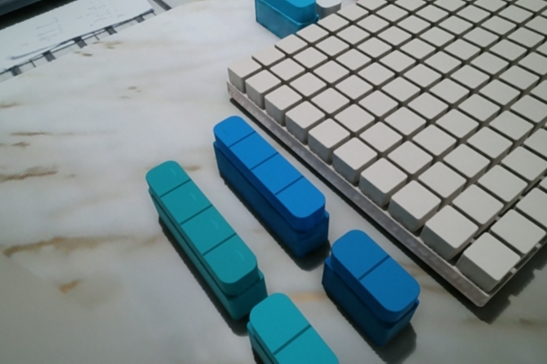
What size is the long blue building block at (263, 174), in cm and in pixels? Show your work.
Real span ≈ 13.7 cm
Edge pixels: (217, 123), (325, 242)
Span in pixels = √((325 - 217)² + (242 - 123)²) = 161 px
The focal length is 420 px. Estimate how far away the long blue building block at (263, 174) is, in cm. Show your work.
Depth = focal length · real span / span in pixels = 420 · 13.7 / 161 = 35.7 cm
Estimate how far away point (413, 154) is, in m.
0.350
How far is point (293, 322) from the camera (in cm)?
25.5
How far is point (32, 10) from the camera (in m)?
0.637
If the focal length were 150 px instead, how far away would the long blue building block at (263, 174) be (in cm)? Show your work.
Depth = focal length · real span / span in pixels = 150 · 13.7 / 161 = 12.8 cm
